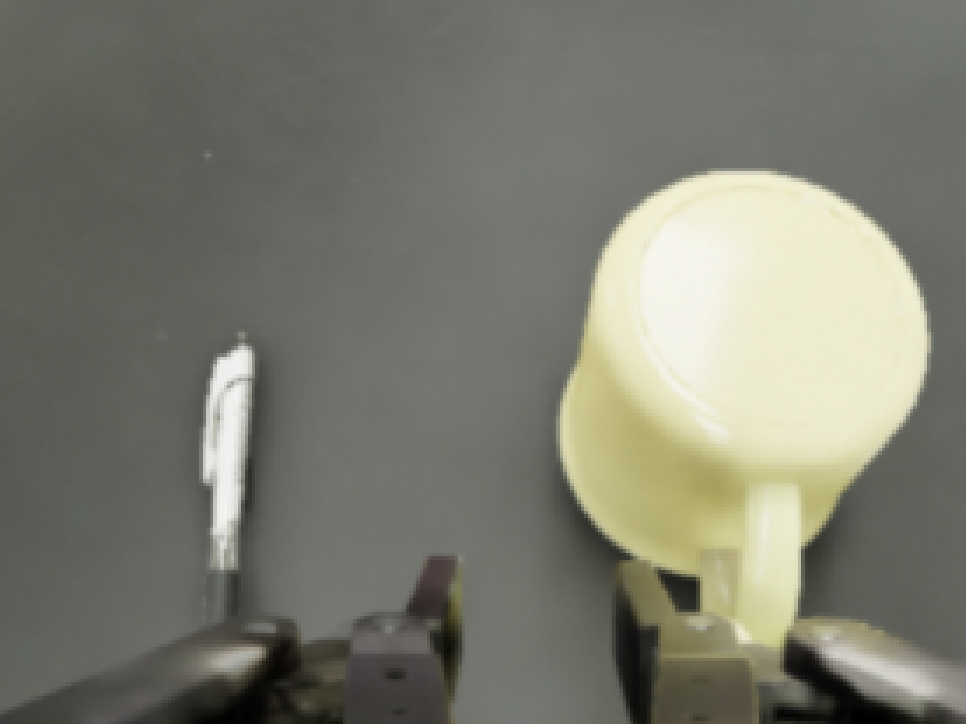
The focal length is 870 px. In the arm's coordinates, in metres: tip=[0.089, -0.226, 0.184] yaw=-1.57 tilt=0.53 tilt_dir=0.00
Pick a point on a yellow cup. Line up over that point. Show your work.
Yellow cup: pixel (719, 334)
Going straight down, the gripper lands at: (536, 661)
Gap right in the picture ≈ 0.041 m
Gap up in the picture ≈ 0.062 m
Picture right, in the arm's axes = (cos(yaw), sin(yaw)) = (cos(-1.57), sin(-1.57)) = (0.001, -1.000)
Picture up, in the arm's axes = (-sin(yaw), cos(yaw)) = (1.000, 0.001)
Move = gap right · picture right + gap up · picture up = 0.041 · (0.001, -1.000) + 0.062 · (1.000, 0.001) = (0.062, -0.041) m
Goal = tip + move = (0.089, -0.226) + (0.062, -0.041) = (0.151, -0.267) m
Length of the move = √(0.062² + (-0.041)²) = 0.074 m
Lined up already (within 0.02 m)? 0.074 ≥ 0.02, so no
